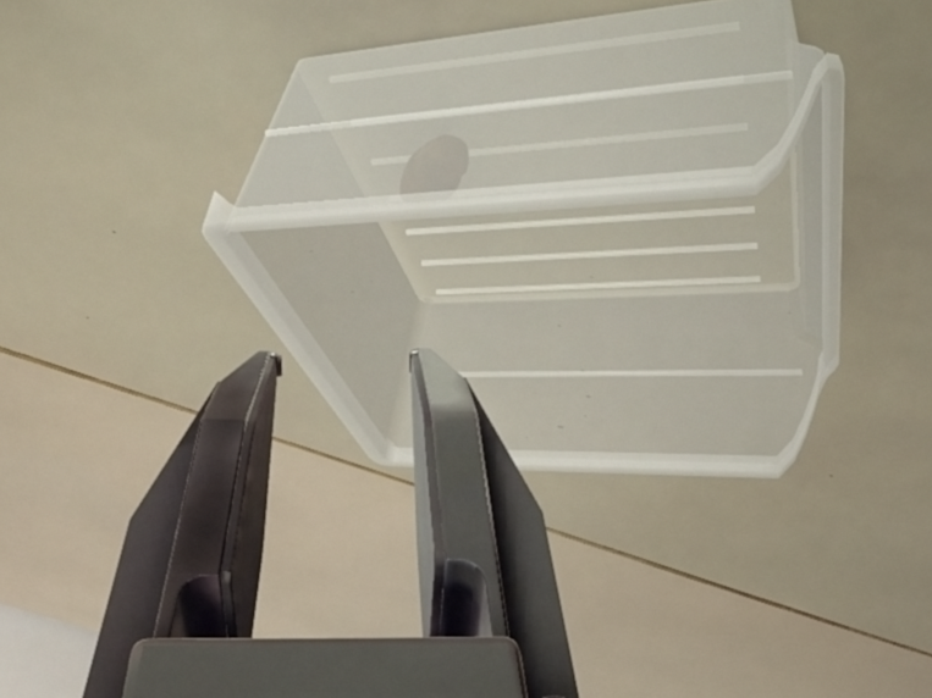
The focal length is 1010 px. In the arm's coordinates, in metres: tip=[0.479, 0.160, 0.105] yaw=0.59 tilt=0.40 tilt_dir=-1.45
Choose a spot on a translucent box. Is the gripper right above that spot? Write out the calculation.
Translucent box: pixel (584, 244)
Going straight down, the gripper lands at: (401, 95)
Offset right in the picture ≈ 0.044 m
Offset up in the picture ≈ -0.040 m
Picture right, in the arm's axes = (cos(yaw), sin(yaw)) = (cos(0.59), sin(0.59)) = (0.831, 0.556)
Picture up, in the arm's axes = (-sin(yaw), cos(yaw)) = (-0.556, 0.831)
Move = offset right × picture right + offset up × picture up = 0.044 × (0.831, 0.556) + (-0.040) × (-0.556, 0.831) = (0.059, -0.009) m
Target = tip + move = (0.479, 0.160) + (0.059, -0.009) = (0.538, 0.151) m
Length of the move = √(0.059² + (-0.009)²) = 0.060 m
Lined up (within 0.02 m)? 0.060 ≥ 0.02, so no
